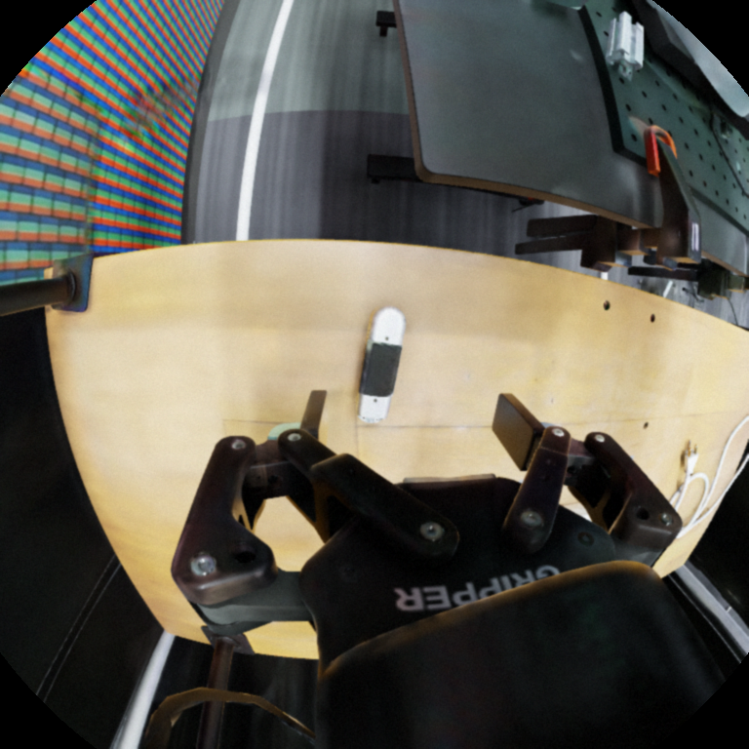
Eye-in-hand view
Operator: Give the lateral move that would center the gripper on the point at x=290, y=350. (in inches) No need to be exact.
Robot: 3 in left.
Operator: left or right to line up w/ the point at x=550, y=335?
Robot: Right.
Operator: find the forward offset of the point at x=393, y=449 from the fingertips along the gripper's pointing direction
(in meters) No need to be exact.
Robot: Approx. 0.07 m.
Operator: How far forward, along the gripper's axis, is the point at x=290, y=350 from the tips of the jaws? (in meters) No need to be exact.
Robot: Approx. 0.08 m.
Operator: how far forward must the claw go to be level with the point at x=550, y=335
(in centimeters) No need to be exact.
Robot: Approx. 8 cm.
